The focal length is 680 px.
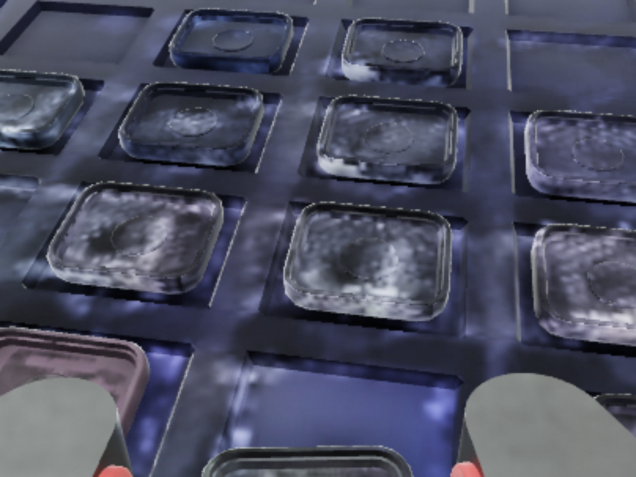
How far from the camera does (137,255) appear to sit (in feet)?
0.69

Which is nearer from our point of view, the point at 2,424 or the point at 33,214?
the point at 2,424

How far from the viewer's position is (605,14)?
1.048 ft

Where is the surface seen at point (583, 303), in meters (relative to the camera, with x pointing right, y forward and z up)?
(0.076, 0.193, -0.019)

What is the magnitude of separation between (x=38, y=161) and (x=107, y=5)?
11.6 cm

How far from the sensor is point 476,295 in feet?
0.65

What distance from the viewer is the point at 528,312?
197 mm

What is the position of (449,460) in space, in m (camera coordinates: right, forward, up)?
(0.033, 0.165, -0.055)

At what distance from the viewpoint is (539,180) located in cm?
22.9

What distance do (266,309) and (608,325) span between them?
9.5 cm

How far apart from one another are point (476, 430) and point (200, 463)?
76 mm

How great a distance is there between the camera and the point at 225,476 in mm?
156

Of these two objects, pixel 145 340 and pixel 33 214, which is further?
pixel 33 214

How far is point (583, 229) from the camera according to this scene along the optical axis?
0.21m

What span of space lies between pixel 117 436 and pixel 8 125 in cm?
18.2

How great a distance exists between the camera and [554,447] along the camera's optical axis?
4.34 inches
